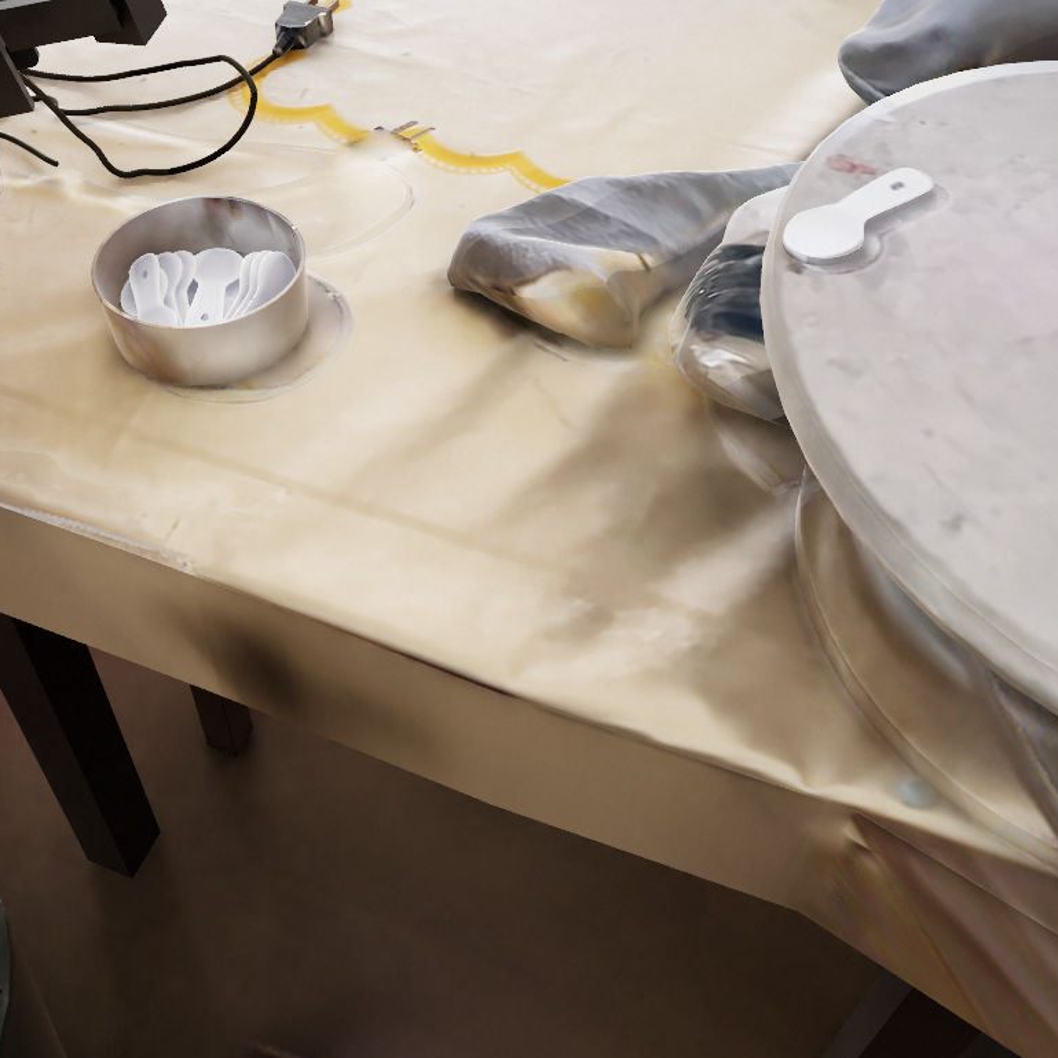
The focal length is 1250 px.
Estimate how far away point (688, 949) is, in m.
1.180
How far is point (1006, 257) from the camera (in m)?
0.452
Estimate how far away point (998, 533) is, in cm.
36.5
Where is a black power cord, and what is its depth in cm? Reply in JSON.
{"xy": [189, 167], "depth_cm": 69.6}
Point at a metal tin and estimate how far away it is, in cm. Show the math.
Pixel: (230, 215)
Opposite edges: (98, 295), (306, 284)
Apparent span = sqrt((306 - 98)**2 + (295 - 284)**2) = 208 px
Real span ~ 10.0 cm
Depth = focal length * real span / apparent span = 1250 * 10.0 / 208 = 60.1 cm
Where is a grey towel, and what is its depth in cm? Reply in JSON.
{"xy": [527, 255], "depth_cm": 58.7}
